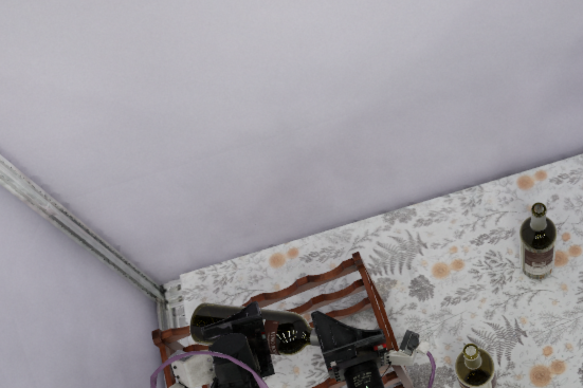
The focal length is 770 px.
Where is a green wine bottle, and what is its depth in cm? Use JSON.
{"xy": [534, 228], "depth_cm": 150.0}
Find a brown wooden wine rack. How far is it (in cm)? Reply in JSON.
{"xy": [331, 275], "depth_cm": 150.9}
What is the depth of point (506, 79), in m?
1.51
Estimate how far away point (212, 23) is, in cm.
117.1
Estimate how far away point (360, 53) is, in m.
1.32
